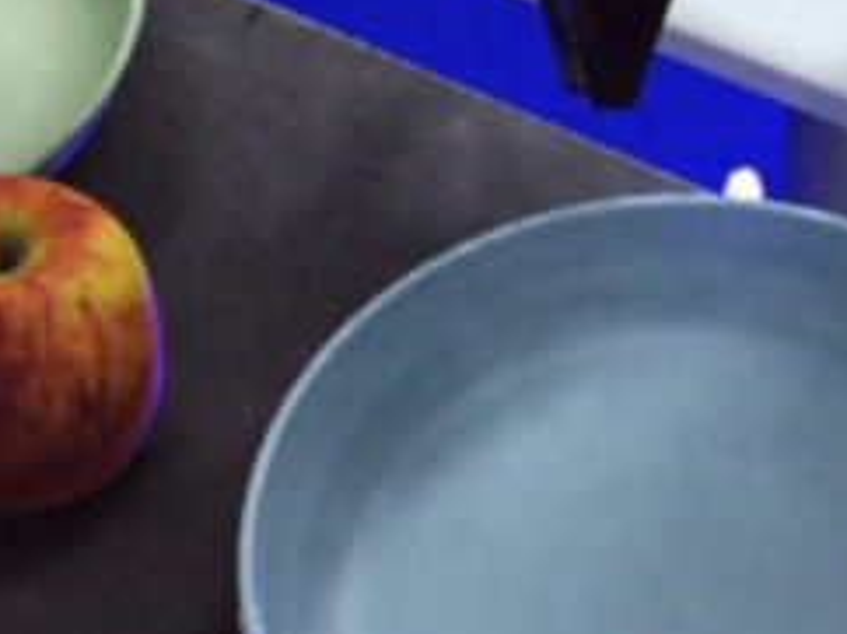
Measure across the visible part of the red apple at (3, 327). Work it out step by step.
True size: about 7.6 cm
Endpoints: (3, 175), (3, 510)
Size in pixels = 510 - 175 = 335 px
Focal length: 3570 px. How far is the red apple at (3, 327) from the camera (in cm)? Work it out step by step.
Distance from the camera = focal length * true size / size in pixels = 3570 * 7.6 / 335 = 81.0 cm
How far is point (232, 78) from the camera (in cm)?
93.2
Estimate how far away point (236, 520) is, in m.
0.826
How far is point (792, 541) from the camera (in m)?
0.803
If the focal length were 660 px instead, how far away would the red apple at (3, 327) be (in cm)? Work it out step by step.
Distance from the camera = focal length * true size / size in pixels = 660 * 7.6 / 335 = 15.0 cm
